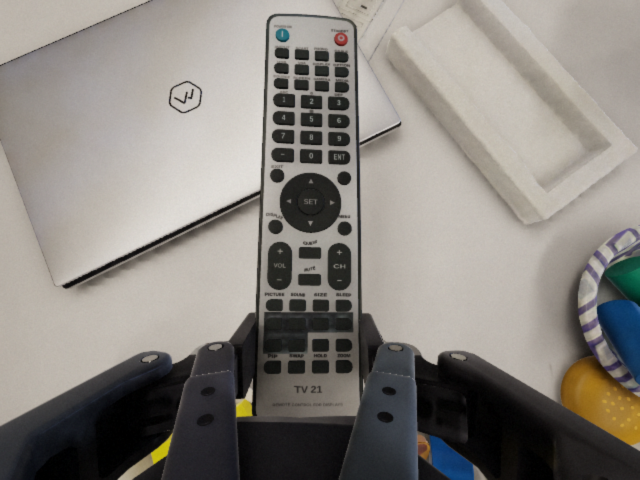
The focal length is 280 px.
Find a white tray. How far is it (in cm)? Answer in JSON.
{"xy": [518, 124], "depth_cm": 27.5}
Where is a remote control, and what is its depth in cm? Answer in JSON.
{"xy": [313, 267], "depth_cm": 13.2}
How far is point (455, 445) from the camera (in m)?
0.084
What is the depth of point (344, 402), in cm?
12.3
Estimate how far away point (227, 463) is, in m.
0.047
